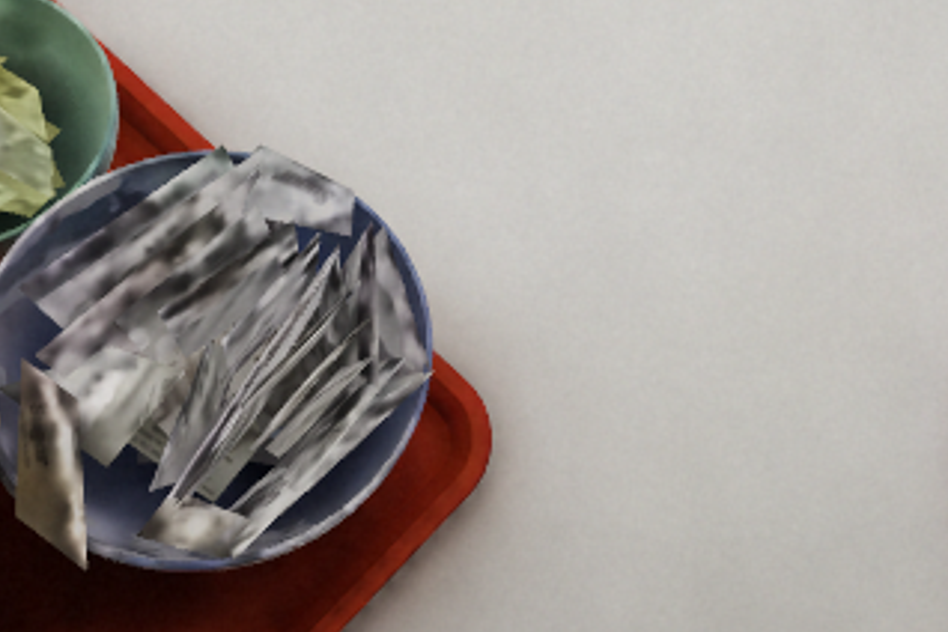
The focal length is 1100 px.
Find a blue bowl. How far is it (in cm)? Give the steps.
Pixel: (302, 332)
Edge pixels: (187, 152), (229, 568)
Apparent span = √((229 − 187)² + (568 − 152)²) = 418 px
Real span ≈ 15.1 cm
Depth = focal length × real span ÷ apparent span = 1100 × 15.1 ÷ 418 = 39.7 cm
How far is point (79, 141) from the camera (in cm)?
45.6
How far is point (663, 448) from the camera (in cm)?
46.7
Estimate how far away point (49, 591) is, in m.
0.396
